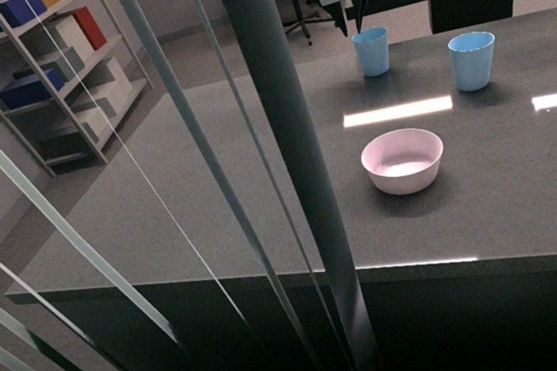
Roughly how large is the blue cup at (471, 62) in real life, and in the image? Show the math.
Physical span: about 10.8 cm
Endpoints: (471, 32), (471, 90)
Span in pixels = 90 - 32 = 58 px
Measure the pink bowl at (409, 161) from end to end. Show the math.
Physical span: about 11.9 cm
Endpoints: (371, 177), (441, 142)
Span in pixels = sqrt((441 - 371)^2 + (177 - 142)^2) = 78 px
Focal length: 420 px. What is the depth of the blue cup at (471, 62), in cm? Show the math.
Distance from the camera = focal length * physical span / span in pixels = 420 * 10.8 / 58 = 78.2 cm
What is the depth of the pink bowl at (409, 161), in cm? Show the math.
Distance from the camera = focal length * physical span / span in pixels = 420 * 11.9 / 78 = 64.1 cm
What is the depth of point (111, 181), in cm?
92.5
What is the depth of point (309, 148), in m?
0.365
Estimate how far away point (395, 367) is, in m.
0.759
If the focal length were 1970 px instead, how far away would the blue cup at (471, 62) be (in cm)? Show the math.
Distance from the camera = focal length * physical span / span in pixels = 1970 * 10.8 / 58 = 366.8 cm
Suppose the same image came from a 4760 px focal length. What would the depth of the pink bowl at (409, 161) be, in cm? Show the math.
Distance from the camera = focal length * physical span / span in pixels = 4760 * 11.9 / 78 = 726.2 cm
